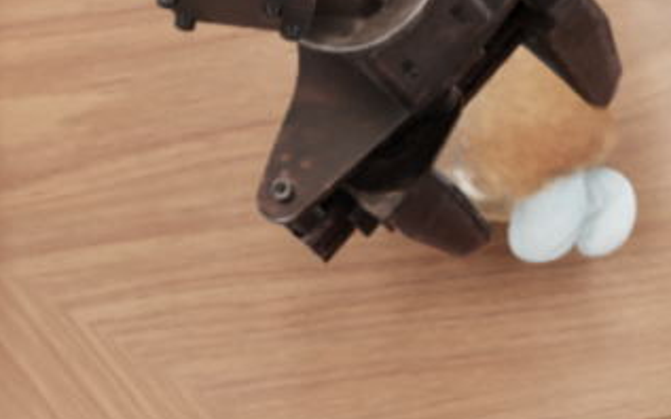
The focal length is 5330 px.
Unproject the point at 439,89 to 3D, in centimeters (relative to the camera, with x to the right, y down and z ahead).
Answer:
(2.3, -2.6, 116.5)

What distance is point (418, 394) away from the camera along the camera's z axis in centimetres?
122.6

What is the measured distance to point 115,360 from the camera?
1239 mm

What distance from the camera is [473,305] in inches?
48.82

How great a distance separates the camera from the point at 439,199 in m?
1.19

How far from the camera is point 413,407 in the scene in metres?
1.22

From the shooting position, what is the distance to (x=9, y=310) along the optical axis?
49.25 inches

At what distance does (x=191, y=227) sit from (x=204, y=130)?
2.9cm

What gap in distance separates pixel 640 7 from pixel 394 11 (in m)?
0.18

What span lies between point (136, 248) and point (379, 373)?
7.0 cm

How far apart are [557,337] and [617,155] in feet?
0.18

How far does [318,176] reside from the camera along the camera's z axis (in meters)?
1.17

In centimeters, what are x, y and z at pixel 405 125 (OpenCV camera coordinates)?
(1.5, -1.8, 116.6)

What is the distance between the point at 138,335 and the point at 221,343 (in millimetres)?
20

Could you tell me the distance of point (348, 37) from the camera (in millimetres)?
1125

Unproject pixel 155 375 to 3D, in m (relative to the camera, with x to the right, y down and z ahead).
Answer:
(-0.042, 0.039, 1.236)

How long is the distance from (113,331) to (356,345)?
0.189ft

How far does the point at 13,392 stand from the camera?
1237mm
